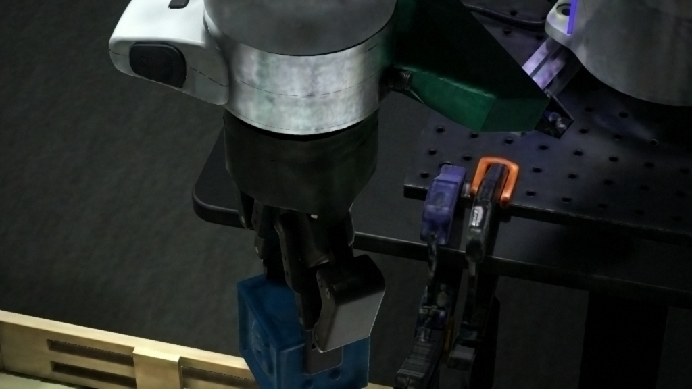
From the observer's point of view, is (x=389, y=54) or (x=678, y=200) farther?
(x=678, y=200)

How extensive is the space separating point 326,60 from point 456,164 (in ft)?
1.69

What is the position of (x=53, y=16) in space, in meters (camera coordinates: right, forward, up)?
(-0.438, 2.729, 0.266)

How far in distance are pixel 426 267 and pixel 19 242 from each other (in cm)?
53.0

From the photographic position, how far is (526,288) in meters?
2.30

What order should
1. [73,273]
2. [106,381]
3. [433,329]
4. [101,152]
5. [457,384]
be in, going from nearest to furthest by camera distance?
[106,381] < [433,329] < [457,384] < [73,273] < [101,152]

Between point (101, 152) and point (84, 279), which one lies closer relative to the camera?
point (84, 279)

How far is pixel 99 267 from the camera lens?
2.34 meters

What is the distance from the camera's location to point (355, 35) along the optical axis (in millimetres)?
795

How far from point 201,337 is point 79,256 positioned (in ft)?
0.72

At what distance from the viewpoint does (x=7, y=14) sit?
2.73m

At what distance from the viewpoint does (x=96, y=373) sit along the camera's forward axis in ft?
3.93

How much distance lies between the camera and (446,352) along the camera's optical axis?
1286mm

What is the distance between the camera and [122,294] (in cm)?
230.2

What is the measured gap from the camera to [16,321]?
3.868ft

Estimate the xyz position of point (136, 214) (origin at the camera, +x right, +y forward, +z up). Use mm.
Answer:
(-276, 2410, -26)

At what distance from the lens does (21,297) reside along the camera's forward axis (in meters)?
2.30

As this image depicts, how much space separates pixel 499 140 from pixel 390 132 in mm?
83

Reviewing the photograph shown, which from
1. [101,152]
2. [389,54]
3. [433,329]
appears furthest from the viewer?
[101,152]

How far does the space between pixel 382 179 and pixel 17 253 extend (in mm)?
1144

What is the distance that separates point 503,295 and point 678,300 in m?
1.06

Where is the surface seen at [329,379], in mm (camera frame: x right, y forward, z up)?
(-9, 975, -99)

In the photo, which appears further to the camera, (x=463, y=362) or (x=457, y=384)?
(x=457, y=384)
